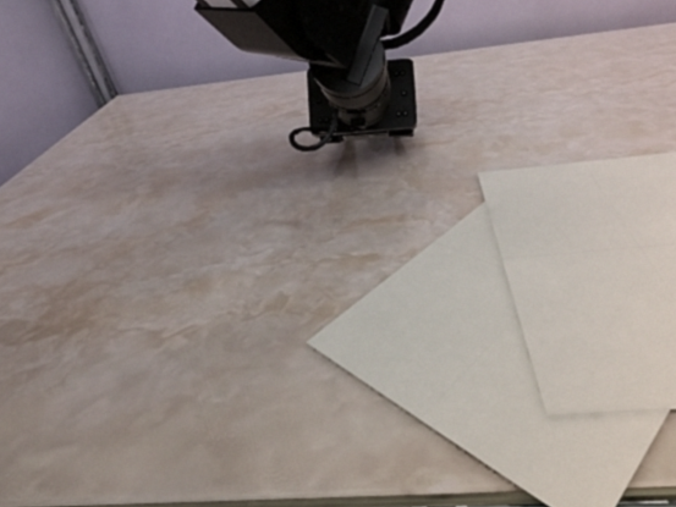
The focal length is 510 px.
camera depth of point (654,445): 9 in.
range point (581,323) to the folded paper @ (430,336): 3 in.
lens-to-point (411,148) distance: 21 in.
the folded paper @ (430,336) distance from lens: 12 in.
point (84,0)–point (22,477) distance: 32 in.
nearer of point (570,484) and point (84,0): Point (570,484).
